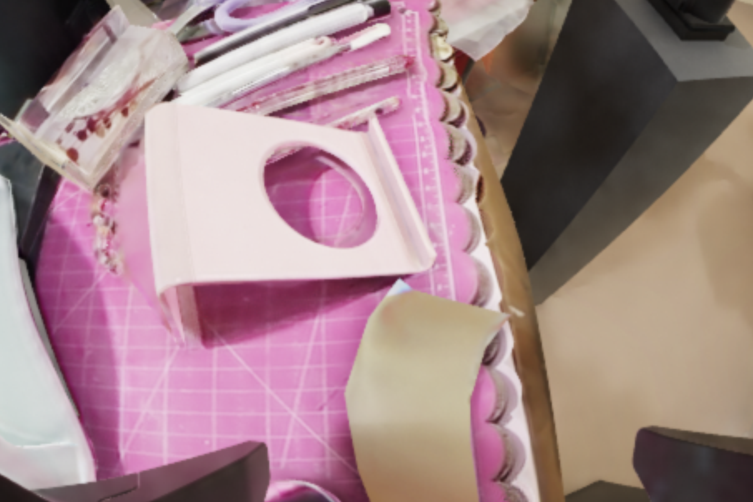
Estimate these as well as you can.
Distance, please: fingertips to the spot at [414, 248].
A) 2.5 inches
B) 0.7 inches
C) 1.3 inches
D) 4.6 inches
D
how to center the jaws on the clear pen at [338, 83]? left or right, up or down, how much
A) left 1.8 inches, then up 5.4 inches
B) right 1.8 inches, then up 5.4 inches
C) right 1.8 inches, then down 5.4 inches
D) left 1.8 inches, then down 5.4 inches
A
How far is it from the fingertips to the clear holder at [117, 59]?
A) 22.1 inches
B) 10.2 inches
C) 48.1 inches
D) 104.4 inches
B
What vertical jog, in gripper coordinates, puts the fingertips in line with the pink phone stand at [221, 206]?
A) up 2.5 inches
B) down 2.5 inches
A
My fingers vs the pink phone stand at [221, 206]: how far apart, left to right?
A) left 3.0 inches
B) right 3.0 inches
A
